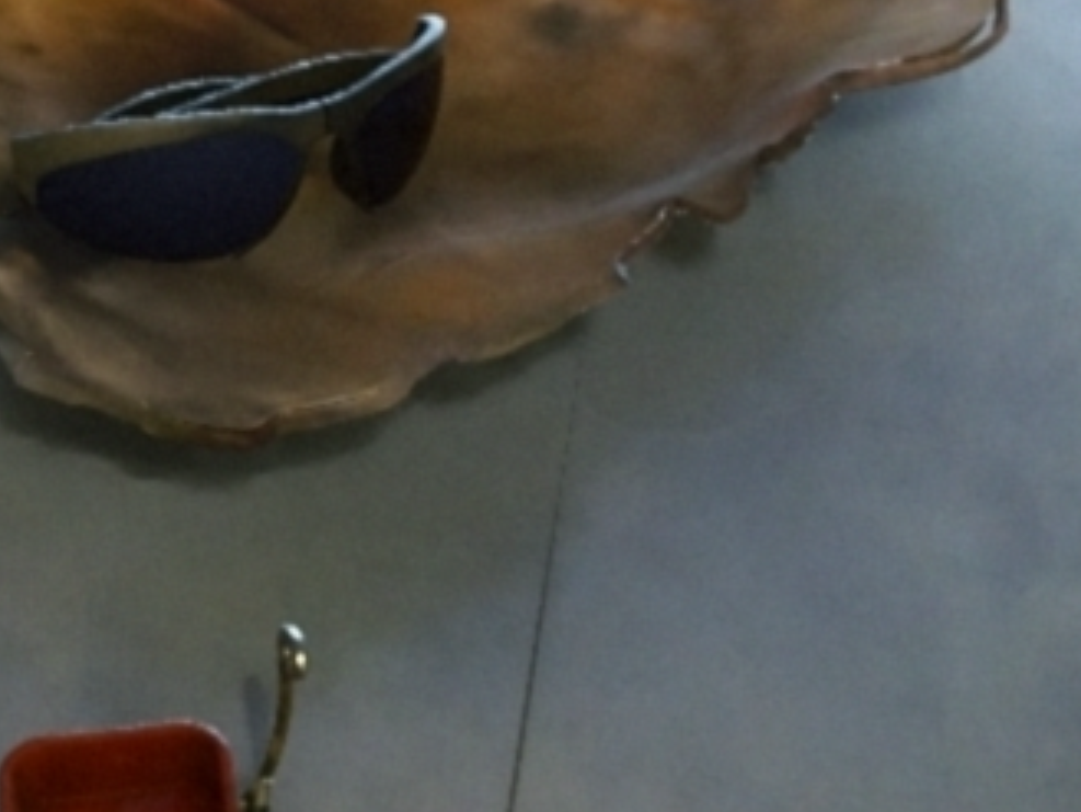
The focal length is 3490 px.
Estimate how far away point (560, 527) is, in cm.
83.4
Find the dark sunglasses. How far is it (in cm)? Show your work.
Location: (175, 162)
Endpoints: (43, 216), (439, 108)
Apparent size = √((439 − 43)² + (216 − 108)²) = 410 px
True size ≈ 11.1 cm
Distance from the camera = focal length × true size ÷ apparent size = 3490 × 11.1 ÷ 410 = 94.5 cm
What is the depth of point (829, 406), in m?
0.854
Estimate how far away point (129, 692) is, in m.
0.811
